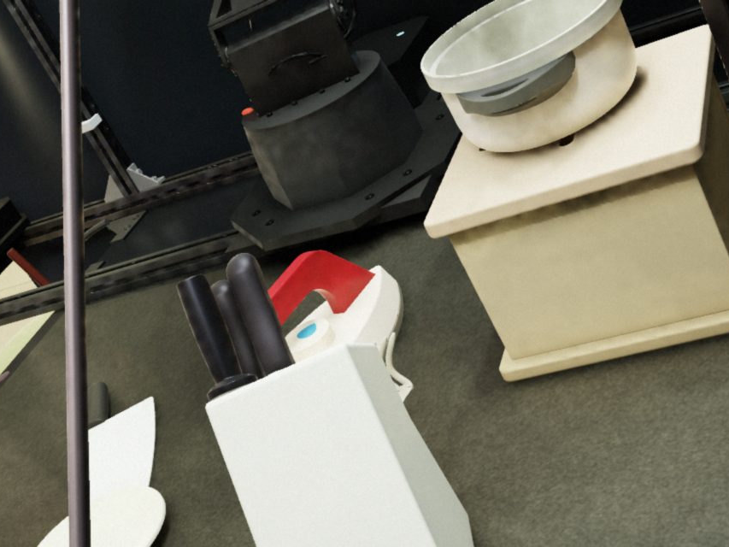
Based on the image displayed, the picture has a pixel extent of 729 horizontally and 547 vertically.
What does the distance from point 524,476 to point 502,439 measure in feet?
0.125

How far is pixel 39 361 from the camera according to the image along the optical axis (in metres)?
1.079

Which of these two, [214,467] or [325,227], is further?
[325,227]

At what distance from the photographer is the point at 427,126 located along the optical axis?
3.379 ft

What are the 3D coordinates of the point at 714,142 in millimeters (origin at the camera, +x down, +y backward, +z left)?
(-70, -675, -188)

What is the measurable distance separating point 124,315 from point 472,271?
47.7 centimetres

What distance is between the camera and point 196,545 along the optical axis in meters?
0.718

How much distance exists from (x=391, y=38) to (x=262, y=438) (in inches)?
25.86

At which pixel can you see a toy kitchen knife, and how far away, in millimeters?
(266, 337), 552 millimeters

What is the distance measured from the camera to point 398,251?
926mm

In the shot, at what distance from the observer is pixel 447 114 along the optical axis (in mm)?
1034

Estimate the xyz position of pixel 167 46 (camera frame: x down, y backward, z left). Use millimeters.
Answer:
(-219, -1205, 191)

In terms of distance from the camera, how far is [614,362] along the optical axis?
0.679 meters

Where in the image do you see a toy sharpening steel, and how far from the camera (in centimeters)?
(199,305), 55.9 centimeters

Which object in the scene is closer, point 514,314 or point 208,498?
point 514,314

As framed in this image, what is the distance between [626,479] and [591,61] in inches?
8.45

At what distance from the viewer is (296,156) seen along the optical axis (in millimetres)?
967

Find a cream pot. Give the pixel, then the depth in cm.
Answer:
(541, 47), 63.4 cm

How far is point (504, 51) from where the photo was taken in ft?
2.443

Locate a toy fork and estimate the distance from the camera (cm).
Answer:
(407, 387), 62.1 cm

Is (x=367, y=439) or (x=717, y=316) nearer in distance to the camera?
(x=367, y=439)
